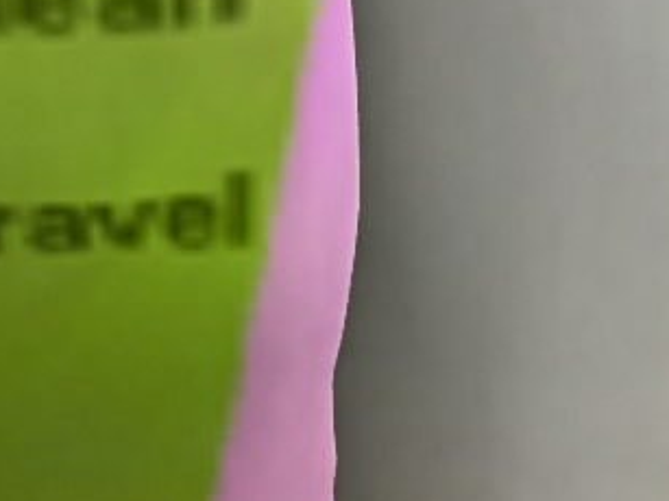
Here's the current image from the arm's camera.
From the lens, the spot at pixel column 506, row 288 is about 3.8 in away.
In this photo, of the spot at pixel column 138, row 247 and the spot at pixel column 534, row 428, the one closer to the camera is the spot at pixel column 138, row 247.
The range from the camera to the spot at pixel column 127, row 364 is 2.8 in.
